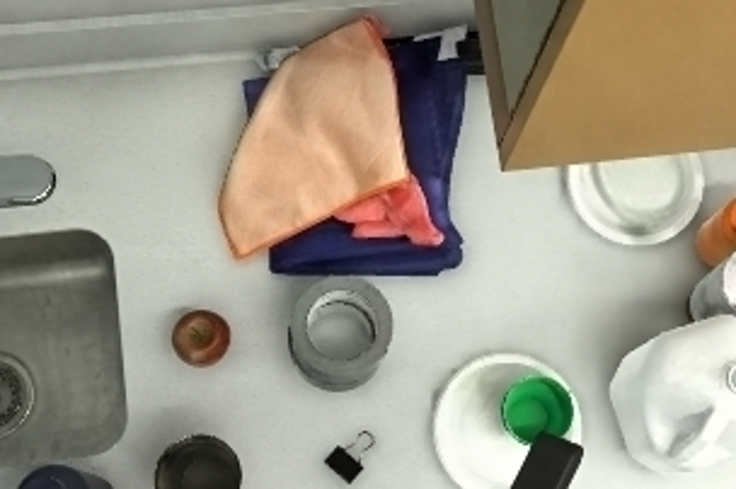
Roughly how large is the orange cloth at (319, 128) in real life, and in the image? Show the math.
True span ≈ 21.9 cm
Edge pixels: (227, 172), (396, 92)
Apparent span = √((396 - 227)² + (172 - 92)²) = 187 px
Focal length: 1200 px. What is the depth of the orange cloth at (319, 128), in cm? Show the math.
Depth = focal length × true span / apparent span = 1200 × 21.9 / 187 = 140.5 cm
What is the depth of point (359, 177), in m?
1.391
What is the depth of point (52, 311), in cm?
152.5
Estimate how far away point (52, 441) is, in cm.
149.0
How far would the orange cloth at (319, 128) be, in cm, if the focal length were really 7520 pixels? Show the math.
Depth = focal length × true span / apparent span = 7520 × 21.9 / 187 = 880.7 cm
